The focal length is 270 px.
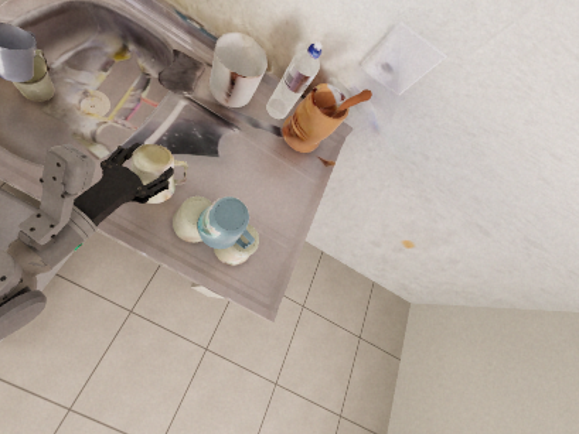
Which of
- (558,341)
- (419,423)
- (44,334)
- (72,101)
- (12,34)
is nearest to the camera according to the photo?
(12,34)

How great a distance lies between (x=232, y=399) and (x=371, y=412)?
0.791 metres

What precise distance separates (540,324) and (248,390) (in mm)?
1311

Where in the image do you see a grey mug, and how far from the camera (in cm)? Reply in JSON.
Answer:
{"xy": [7, 51], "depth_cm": 41.9}

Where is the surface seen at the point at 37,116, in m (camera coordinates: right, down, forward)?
(-0.617, -0.245, 0.554)

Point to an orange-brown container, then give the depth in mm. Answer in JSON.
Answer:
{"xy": [295, 130], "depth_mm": 686}

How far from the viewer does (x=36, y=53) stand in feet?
1.681

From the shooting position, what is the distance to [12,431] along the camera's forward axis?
3.065ft

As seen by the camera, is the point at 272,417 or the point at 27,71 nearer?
the point at 27,71

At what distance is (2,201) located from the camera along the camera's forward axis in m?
0.852

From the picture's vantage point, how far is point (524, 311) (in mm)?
1403

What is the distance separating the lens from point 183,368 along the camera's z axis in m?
1.243

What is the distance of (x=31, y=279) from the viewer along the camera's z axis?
0.309 metres

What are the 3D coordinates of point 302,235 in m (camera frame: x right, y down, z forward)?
(0.017, 0.040, 0.671)

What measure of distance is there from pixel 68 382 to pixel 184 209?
113.9cm

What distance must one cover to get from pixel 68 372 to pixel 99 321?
20.7 centimetres

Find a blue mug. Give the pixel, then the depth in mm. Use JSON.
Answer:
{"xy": [230, 217], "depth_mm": 434}

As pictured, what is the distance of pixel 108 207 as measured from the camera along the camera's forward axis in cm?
36.2

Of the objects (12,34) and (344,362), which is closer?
(12,34)

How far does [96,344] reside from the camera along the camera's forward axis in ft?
3.632
